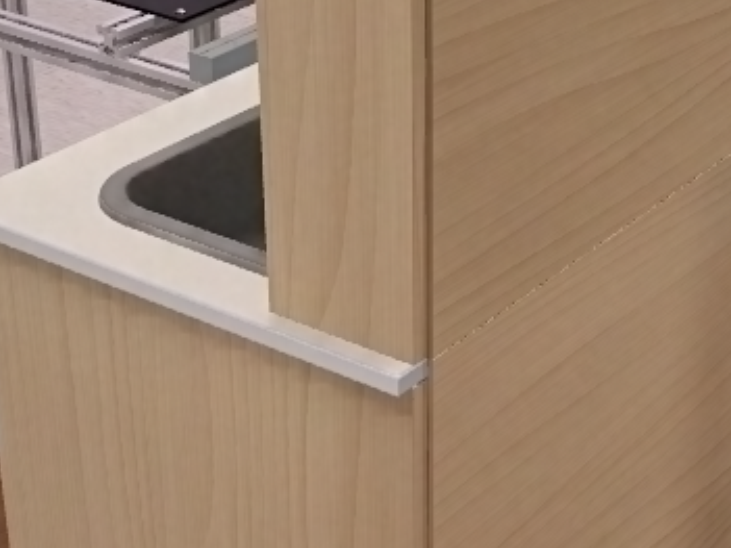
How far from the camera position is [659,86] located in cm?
87.9

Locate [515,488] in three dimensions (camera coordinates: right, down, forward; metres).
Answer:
(0.070, 0.099, 0.876)

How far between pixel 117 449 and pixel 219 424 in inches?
3.14

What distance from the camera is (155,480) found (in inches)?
36.28

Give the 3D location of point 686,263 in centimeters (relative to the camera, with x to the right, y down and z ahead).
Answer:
(16.4, -0.5, 95.7)

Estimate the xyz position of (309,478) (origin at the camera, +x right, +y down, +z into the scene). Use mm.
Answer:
(-25, 91, 849)

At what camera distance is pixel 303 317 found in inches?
31.98

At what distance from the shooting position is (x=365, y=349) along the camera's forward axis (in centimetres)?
79.5

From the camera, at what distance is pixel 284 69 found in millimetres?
763

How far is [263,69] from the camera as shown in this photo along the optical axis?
2.527ft

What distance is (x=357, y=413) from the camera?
0.813 meters

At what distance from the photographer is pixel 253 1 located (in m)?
1.341

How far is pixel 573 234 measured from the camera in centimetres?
85.3

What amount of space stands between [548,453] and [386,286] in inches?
6.44

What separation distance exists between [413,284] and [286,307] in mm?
76
